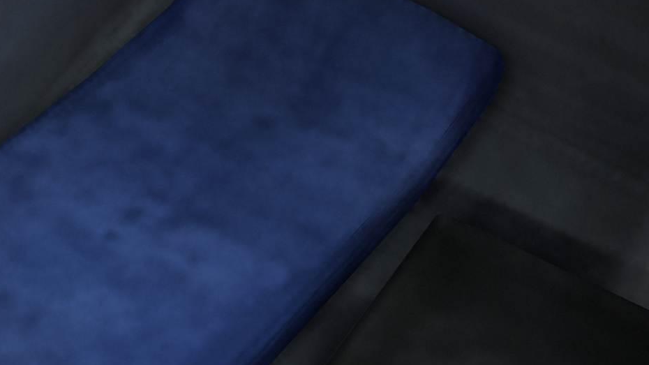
- distance the blue slab at pixel [224, 206] to the surface at [337, 227] (mm): 19
- distance the surface at [367, 40] to the surface at [125, 186] (mm): 53
- distance the surface at [626, 331] to the surface at [480, 338] (mm): 24
- distance the surface at [174, 262] to the surface at [492, 358] (mm): 52
- measured depth of the blue slab at pixel [224, 206] (mm): 165
- the surface at [480, 338] observed depth (mm): 150
